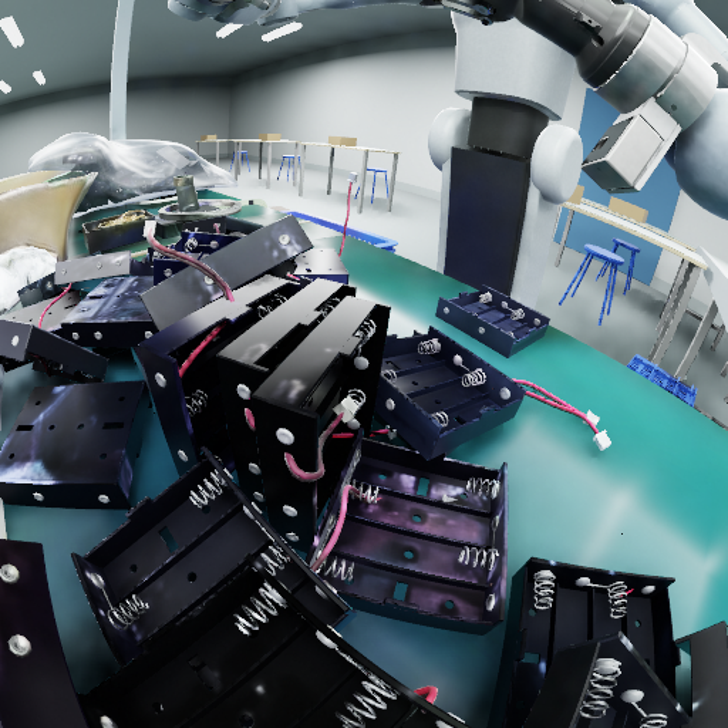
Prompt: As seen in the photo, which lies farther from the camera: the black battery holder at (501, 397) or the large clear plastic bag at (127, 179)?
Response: The large clear plastic bag is more distant.

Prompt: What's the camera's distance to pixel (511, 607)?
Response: Depth: 0.094 m.

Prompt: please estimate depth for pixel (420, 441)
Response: About 0.127 m.

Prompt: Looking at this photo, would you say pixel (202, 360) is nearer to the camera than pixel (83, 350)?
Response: yes

